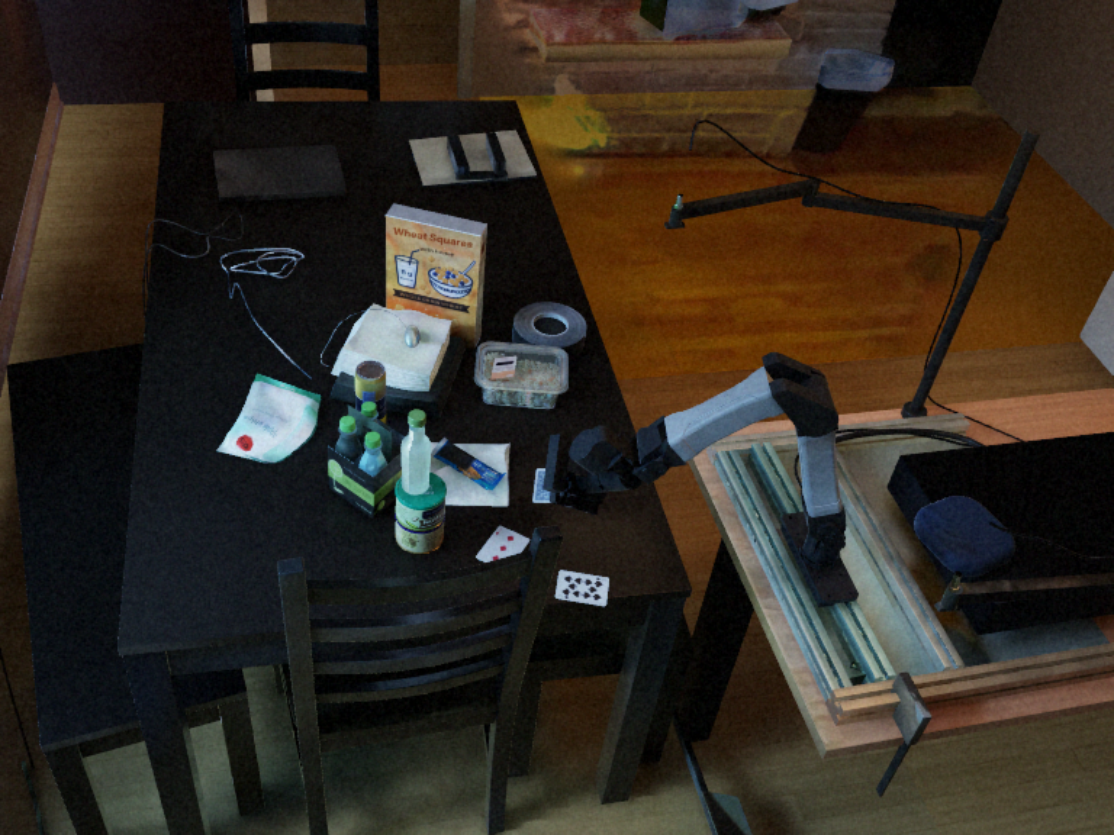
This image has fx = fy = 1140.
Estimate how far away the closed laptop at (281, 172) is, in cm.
272.1
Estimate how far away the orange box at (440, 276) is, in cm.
233.8
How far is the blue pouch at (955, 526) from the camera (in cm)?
189.6
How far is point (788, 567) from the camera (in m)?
2.014
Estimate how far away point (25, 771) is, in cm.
238.8
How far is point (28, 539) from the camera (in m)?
2.292
